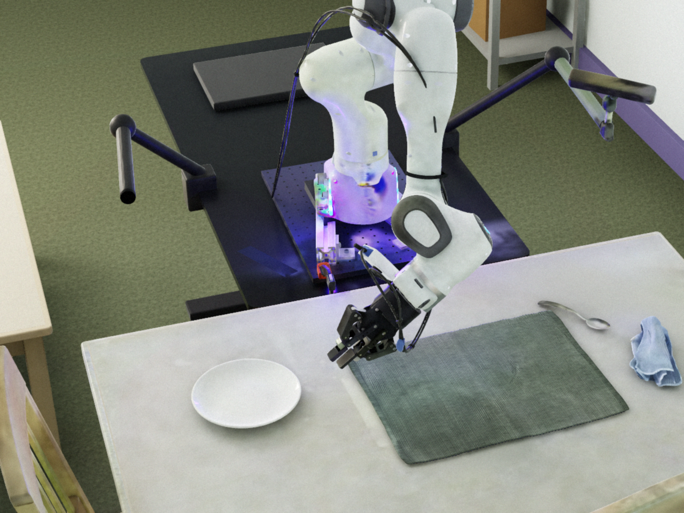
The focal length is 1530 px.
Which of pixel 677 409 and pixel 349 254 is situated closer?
pixel 677 409

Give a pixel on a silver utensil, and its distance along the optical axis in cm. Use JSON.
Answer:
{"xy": [596, 325], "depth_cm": 292.6}

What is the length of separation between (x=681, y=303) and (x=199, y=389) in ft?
3.13

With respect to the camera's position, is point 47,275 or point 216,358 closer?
point 216,358

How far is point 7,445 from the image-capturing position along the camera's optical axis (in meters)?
2.48

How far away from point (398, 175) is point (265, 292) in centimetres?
51.3

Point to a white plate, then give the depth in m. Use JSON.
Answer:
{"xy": [268, 398], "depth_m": 2.753}

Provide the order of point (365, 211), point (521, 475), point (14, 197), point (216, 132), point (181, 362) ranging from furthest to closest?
point (14, 197), point (216, 132), point (365, 211), point (181, 362), point (521, 475)

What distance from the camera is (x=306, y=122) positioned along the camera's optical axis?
12.114 ft

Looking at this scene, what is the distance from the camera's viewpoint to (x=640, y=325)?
2886mm

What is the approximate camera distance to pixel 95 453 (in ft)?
12.52

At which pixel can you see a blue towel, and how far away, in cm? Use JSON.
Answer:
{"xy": [651, 353], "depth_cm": 278.8}

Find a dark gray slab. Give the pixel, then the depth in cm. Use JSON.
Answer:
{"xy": [238, 71], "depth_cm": 388.0}

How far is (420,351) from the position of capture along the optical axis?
287.1cm

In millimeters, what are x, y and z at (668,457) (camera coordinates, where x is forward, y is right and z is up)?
(2607, 555, -342)

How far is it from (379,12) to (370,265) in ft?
2.15

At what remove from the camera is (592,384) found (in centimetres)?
277.3

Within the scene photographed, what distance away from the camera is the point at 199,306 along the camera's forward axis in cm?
415.5

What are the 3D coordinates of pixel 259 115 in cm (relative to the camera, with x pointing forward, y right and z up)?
(373.1, -20.1, 34.4)

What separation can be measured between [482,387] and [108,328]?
5.695 ft

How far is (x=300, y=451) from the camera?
2.65 m
